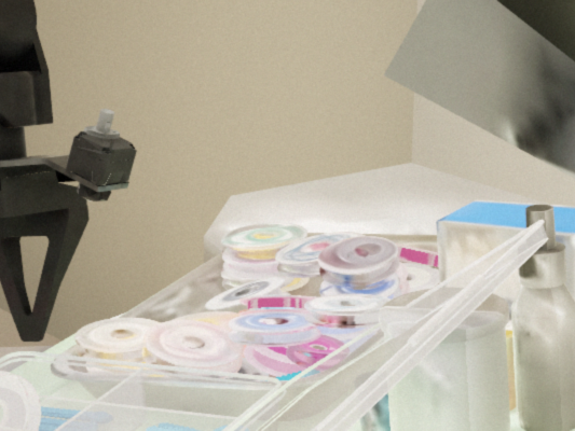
sensor-to-elastic spool near column 325, row 314 distance (feet) = 4.0
distant one of point column 430, row 26, the bottle near column 559, row 384 = point column 430, row 26
point column 468, row 68 camera range (feet) = 5.9
